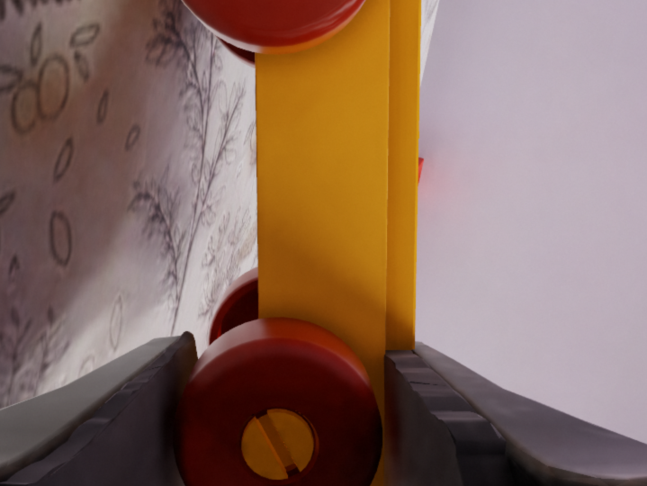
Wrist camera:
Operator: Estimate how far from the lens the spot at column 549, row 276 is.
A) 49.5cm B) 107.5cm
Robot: A)
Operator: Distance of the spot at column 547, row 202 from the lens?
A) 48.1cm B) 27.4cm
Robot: A)
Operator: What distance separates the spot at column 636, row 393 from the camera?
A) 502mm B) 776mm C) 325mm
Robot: A)
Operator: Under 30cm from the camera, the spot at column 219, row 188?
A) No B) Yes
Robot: B)
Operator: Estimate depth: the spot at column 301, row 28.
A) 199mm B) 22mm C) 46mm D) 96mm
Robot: D)
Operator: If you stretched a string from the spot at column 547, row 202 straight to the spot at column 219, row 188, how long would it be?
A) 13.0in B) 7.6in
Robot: A)
